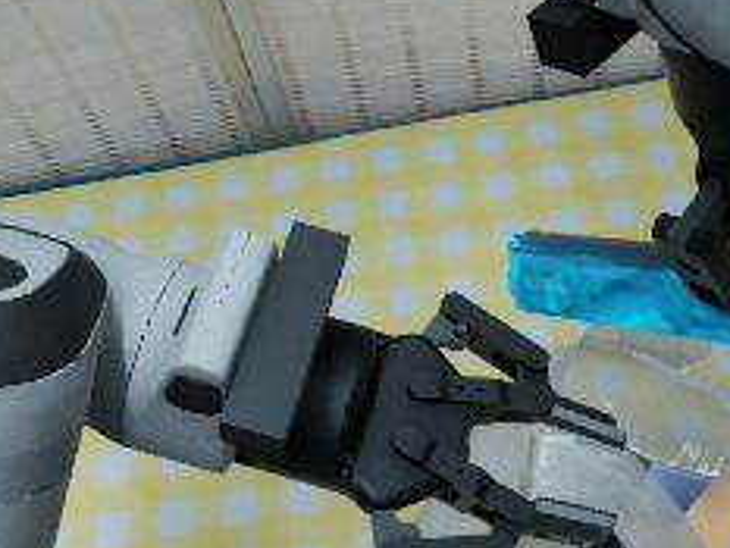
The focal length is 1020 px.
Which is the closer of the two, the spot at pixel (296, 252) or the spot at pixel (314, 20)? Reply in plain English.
The spot at pixel (296, 252) sits closer.
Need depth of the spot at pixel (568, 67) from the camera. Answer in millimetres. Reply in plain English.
The depth is 405 millimetres.
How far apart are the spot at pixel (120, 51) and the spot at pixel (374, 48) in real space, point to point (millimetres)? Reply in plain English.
About 253 millimetres.
